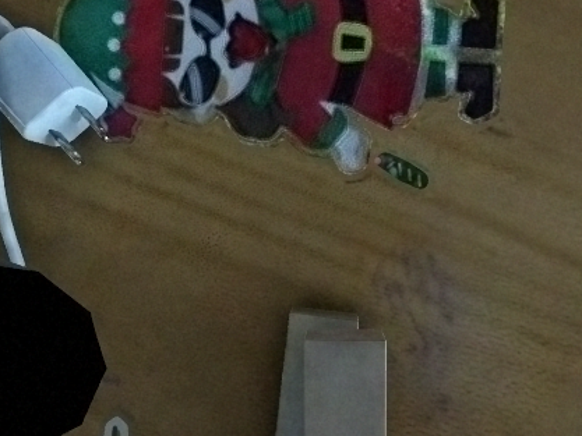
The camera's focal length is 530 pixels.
more distant of the spot at pixel (x=455, y=222) / the wooden blocks seen at (x=342, y=408):
The spot at pixel (x=455, y=222)
3D distance between the spot at pixel (x=247, y=9) and the wooden blocks seen at (x=342, y=408):
147mm
camera-to-spot at pixel (x=427, y=319) distance:
194mm
